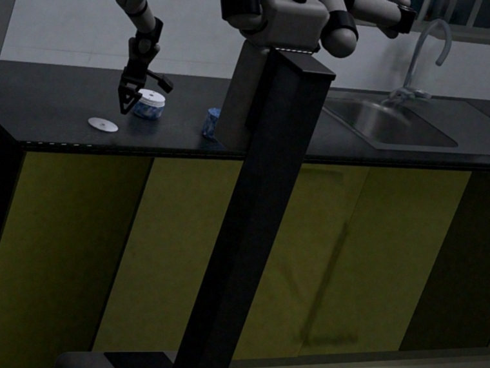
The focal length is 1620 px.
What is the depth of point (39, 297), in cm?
448.2
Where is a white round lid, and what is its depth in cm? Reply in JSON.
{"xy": [99, 122], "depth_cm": 443.0}
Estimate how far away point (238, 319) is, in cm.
420.2
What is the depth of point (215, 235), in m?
4.734
